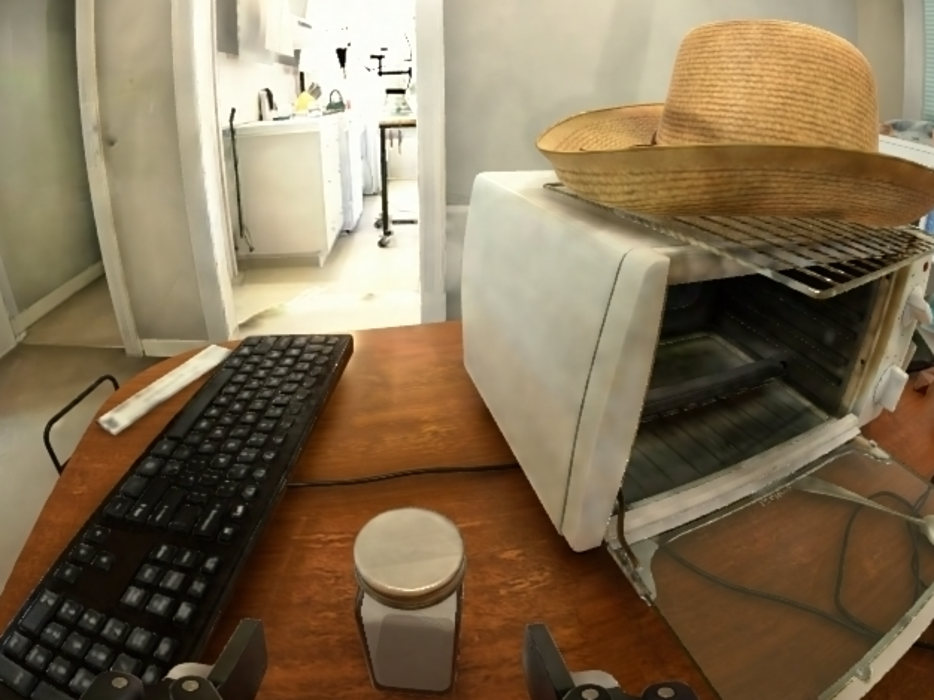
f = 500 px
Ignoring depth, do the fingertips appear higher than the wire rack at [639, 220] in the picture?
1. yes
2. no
2.

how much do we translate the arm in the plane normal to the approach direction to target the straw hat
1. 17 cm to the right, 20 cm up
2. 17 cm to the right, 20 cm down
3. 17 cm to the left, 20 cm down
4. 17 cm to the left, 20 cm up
1.

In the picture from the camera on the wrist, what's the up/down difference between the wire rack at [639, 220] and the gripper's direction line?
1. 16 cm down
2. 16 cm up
2.

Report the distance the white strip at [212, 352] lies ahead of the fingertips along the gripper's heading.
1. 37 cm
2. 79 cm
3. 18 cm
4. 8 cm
1.

